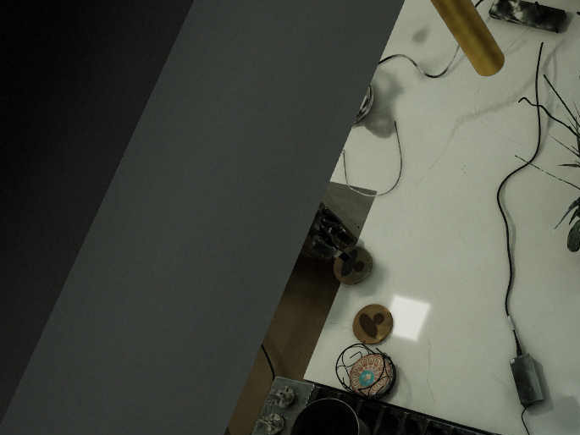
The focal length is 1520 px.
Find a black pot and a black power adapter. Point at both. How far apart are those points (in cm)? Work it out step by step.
Black pot: pixel (314, 431), depth ≈ 345.9 cm
Black power adapter: pixel (522, 375), depth ≈ 333.3 cm
Difference across the image ≈ 47.9 cm
Depth difference = 345.9 − 333.3 = 12.6 cm
Distance = √(difference across the image² + depth difference²) = √(47.9² + 12.6²) = 49.5 cm
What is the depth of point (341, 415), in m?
3.457
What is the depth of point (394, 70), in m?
3.838
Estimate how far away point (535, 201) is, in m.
3.527
